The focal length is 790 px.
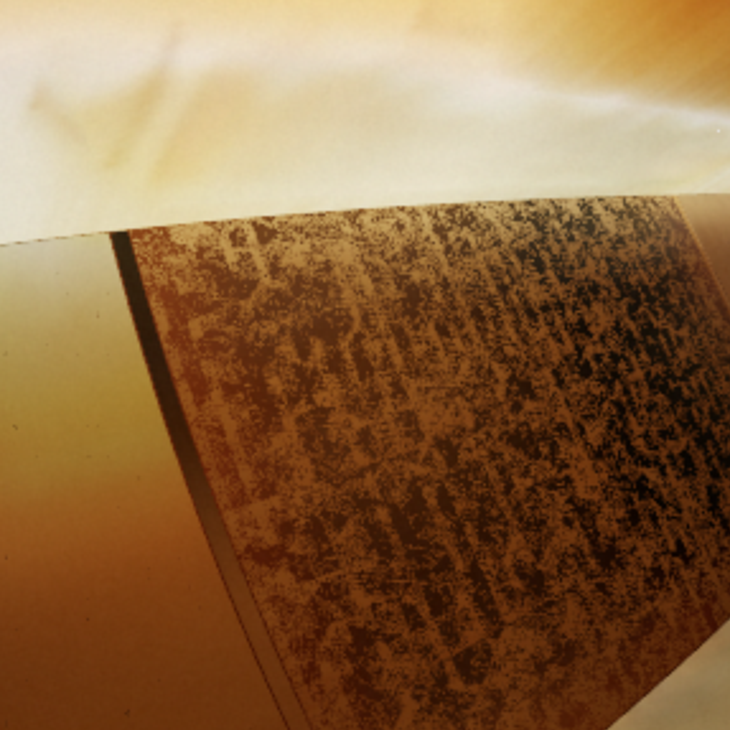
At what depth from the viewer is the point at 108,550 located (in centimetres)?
48.9

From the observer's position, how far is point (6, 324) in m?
0.507

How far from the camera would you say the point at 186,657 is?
0.487 meters

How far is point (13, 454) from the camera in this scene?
47.9cm

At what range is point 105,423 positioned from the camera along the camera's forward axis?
1.709 ft

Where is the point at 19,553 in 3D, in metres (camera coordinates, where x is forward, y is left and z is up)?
(0.458, 0.219, -0.116)

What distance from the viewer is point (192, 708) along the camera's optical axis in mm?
474

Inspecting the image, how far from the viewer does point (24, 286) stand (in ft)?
1.717

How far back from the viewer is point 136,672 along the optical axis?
466 mm

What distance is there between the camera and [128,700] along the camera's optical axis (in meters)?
0.456
